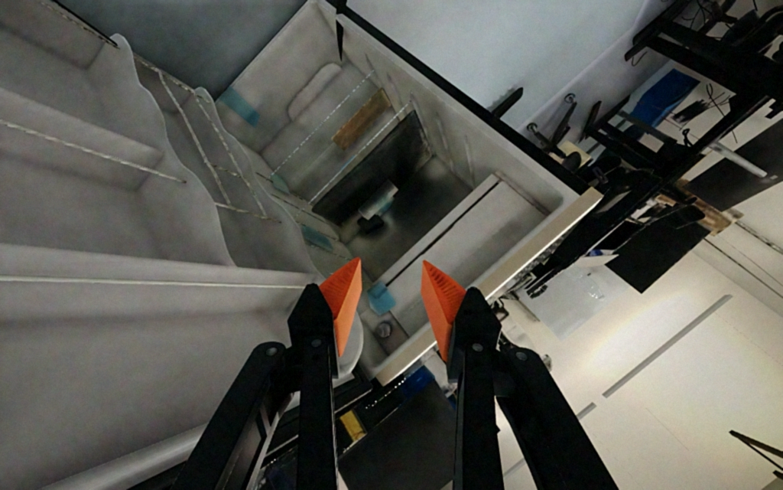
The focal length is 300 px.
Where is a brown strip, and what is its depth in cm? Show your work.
Position in the image: (345, 132)
Edges: (337, 144), (386, 95)
Span in the image = sqrt((386 - 337)^2 + (144 - 95)^2) = 69 px
Real span: about 18.6 cm
Depth = focal length * real span / span in the image = 300 * 18.6 / 69 = 80.9 cm
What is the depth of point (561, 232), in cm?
42.8
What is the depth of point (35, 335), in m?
0.221
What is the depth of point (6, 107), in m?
0.285
